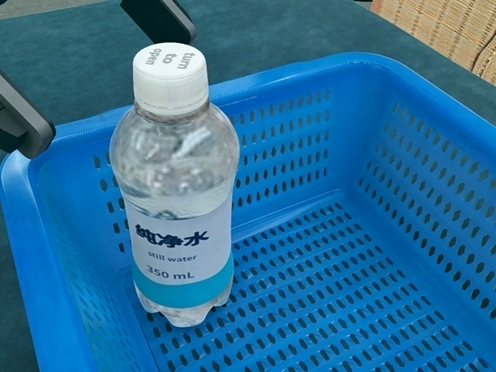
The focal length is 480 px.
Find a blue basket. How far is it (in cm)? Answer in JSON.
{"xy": [51, 267], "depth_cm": 19.6}
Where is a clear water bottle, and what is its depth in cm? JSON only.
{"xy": [198, 168], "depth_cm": 20.0}
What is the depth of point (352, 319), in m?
0.304
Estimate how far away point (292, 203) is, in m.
0.370
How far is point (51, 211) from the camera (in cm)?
24.3
